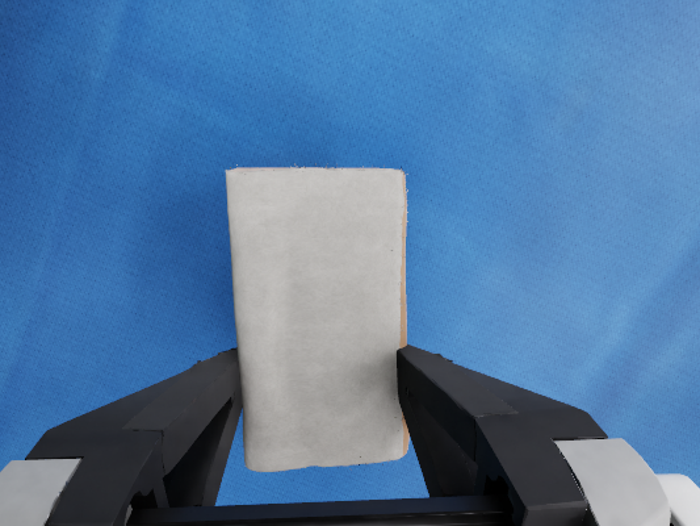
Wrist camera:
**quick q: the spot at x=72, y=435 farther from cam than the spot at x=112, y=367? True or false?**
false

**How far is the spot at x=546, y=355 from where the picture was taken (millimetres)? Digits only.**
222

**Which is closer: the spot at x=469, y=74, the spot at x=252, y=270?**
spot at x=252, y=270

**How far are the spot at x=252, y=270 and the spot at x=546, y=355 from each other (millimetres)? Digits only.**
161

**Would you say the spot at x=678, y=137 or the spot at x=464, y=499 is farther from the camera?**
spot at x=678, y=137

